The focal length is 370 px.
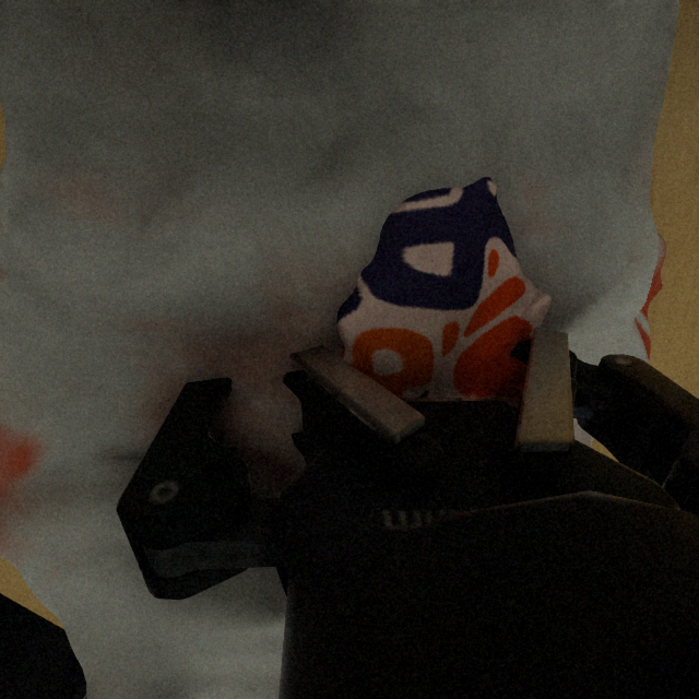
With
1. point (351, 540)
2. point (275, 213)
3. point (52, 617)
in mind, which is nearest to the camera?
point (351, 540)

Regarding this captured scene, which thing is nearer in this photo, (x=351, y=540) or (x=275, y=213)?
(x=351, y=540)

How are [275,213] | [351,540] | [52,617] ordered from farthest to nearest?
[52,617]
[275,213]
[351,540]

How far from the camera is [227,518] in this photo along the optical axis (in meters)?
0.074

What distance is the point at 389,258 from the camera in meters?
0.101

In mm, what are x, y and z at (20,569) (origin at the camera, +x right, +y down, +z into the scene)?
(-94, 63, 106)

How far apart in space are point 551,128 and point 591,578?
0.110 m

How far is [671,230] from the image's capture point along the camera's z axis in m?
0.195

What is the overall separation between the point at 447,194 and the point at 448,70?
0.027m

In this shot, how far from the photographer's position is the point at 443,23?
0.081 m

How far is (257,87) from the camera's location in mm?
71

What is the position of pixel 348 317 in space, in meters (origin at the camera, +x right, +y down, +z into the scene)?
(0.000, -0.009, 0.101)

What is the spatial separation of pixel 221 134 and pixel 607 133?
107 mm

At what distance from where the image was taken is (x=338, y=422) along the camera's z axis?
89mm

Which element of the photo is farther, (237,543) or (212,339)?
(212,339)

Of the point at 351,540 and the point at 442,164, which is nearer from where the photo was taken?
the point at 351,540

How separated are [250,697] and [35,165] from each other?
5.86 inches

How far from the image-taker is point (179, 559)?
0.073 meters

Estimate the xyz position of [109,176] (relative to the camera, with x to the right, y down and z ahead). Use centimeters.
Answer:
(-4.7, -3.4, 7.4)

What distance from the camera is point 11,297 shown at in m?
0.092

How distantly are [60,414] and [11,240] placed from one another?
4.5 centimetres

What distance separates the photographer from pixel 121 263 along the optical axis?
0.087 meters

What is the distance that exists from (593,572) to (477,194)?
0.297 ft
